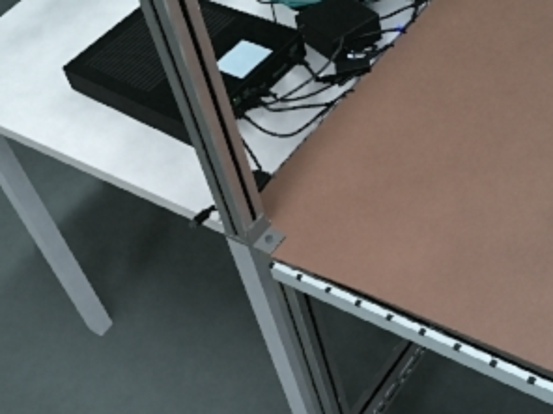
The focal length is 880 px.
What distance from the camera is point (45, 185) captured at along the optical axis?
2392mm

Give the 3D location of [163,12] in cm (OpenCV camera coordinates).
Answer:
(-10.8, -18.5, 83.1)

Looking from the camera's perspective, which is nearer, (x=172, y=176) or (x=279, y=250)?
(x=279, y=250)

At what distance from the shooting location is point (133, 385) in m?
1.881

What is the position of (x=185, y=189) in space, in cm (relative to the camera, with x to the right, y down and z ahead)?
(-12.2, -2.4, 117.7)

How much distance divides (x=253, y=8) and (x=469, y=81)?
0.413m

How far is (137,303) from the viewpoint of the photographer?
2.037m

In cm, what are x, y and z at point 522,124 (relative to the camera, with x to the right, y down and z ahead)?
(30.9, -10.5, 112.2)

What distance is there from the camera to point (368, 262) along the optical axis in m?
1.021

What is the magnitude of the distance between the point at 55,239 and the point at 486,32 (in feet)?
3.154

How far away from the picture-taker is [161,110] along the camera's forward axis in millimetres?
1225

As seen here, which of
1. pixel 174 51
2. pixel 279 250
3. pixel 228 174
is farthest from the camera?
pixel 279 250

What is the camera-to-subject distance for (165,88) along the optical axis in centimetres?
125.8

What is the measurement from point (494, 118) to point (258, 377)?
2.933ft

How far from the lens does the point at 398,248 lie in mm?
1025

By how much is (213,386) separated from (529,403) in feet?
2.064

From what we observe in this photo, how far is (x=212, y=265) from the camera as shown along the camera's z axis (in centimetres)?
206.8

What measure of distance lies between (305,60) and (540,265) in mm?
469

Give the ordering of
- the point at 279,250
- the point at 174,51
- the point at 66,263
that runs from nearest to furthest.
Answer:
the point at 174,51 → the point at 279,250 → the point at 66,263

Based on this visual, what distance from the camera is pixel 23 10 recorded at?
5.220 feet

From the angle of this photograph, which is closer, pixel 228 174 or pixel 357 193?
pixel 228 174

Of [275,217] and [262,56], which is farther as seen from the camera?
[262,56]

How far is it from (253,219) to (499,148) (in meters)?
0.319
